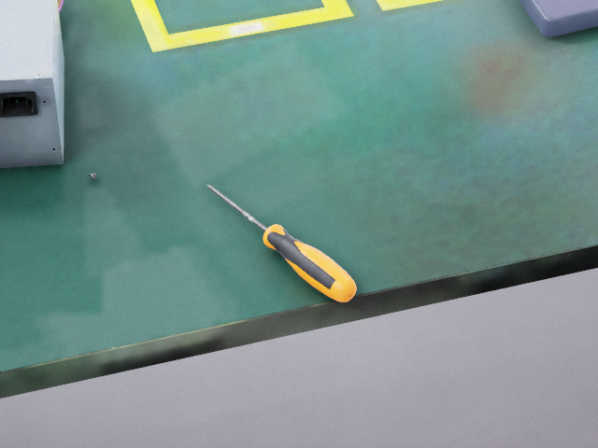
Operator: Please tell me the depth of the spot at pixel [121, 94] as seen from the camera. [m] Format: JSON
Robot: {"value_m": 1.36}
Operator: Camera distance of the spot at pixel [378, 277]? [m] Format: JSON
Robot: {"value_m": 1.20}
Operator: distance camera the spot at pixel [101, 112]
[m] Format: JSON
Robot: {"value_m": 1.34}
